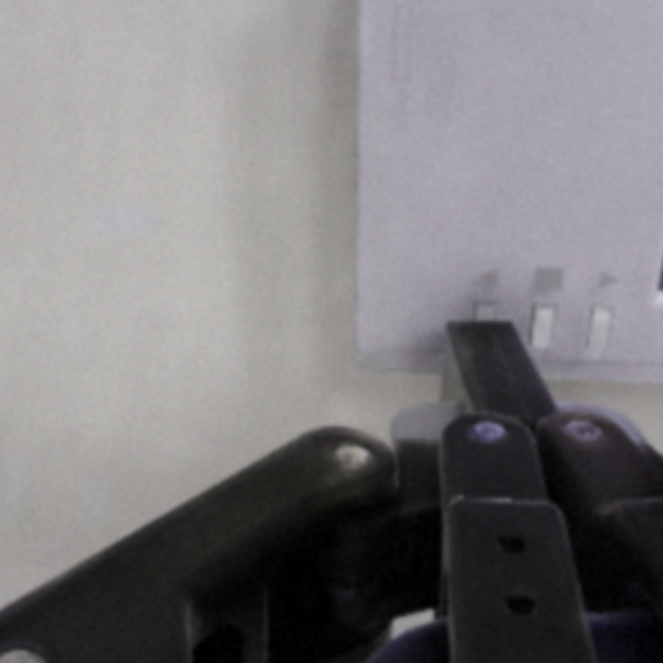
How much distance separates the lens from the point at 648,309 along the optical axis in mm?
170

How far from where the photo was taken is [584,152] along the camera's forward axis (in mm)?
153

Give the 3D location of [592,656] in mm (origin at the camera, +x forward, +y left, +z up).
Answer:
(84, -22, -27)

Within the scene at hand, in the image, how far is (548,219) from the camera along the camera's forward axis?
0.160m

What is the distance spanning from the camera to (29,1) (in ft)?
0.552

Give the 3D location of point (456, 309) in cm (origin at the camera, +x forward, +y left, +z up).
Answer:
(17.2, -2.2, 0.4)

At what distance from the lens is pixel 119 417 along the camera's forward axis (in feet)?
0.740

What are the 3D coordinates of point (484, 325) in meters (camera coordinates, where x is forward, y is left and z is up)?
(0.165, -0.026, 0.002)

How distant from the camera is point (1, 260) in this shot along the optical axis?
7.94 inches

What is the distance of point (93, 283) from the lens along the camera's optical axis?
0.204m

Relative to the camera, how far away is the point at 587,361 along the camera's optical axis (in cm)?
18.1

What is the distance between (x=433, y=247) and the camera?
16.5 cm
